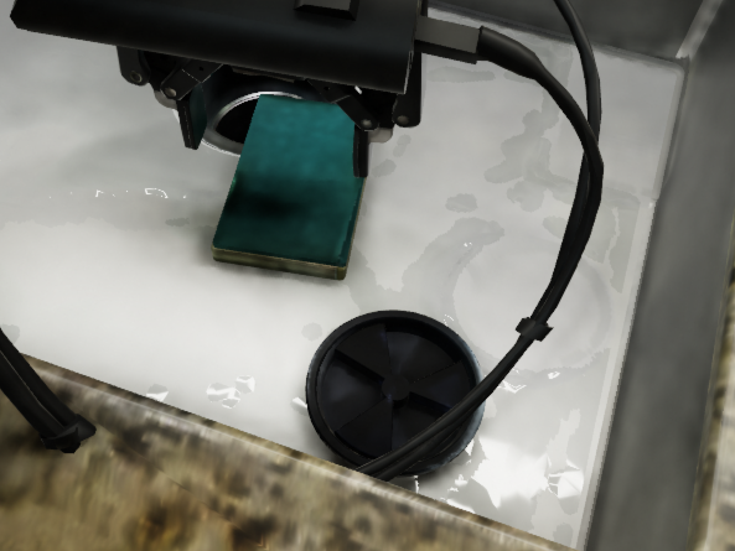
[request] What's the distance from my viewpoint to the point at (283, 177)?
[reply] 47.9 cm
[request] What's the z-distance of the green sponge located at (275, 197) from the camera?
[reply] 47.1 cm
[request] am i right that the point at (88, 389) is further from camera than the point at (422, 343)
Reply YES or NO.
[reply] NO
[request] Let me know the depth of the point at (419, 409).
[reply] 41.8 cm
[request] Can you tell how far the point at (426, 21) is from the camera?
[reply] 27.3 cm
